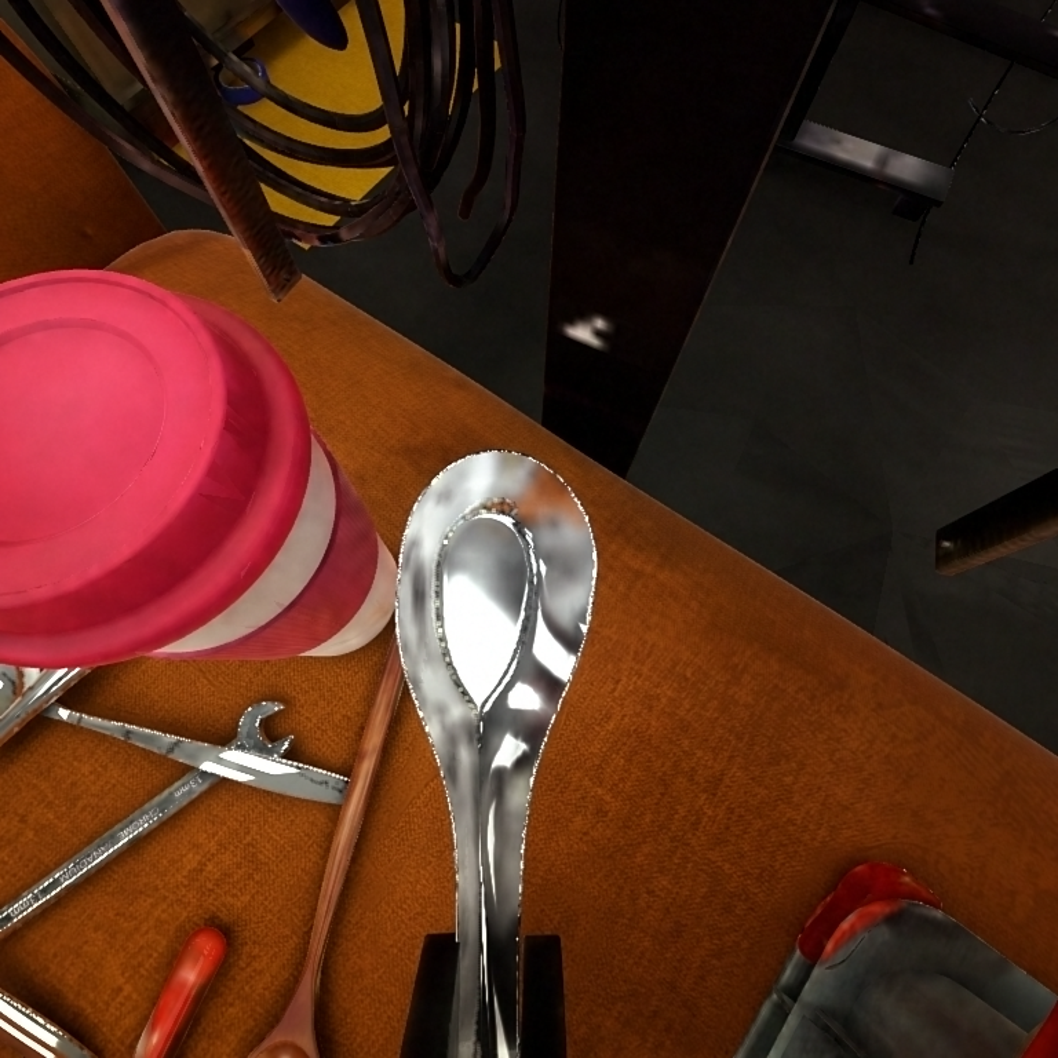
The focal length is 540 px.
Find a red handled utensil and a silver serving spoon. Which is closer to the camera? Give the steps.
Red handled utensil: pixel (164, 1028), depth ≈ 22.3 cm
Silver serving spoon: pixel (493, 641), depth ≈ 12.9 cm
Compare the depths: 12.9 < 22.3
Answer: silver serving spoon
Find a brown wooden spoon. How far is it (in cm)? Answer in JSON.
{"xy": [292, 1031], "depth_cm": 22.1}
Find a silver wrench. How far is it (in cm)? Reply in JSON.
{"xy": [145, 814], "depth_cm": 25.0}
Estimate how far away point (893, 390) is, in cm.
83.0
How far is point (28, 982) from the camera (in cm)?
23.8
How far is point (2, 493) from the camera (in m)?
0.110
